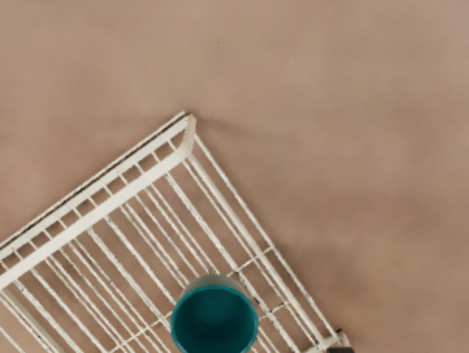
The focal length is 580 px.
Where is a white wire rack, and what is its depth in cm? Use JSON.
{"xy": [142, 182], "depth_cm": 40.9}
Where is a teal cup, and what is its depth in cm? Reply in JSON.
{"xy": [216, 318], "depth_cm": 46.9}
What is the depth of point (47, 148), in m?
0.573
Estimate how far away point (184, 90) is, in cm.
55.5
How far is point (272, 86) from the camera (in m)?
0.555
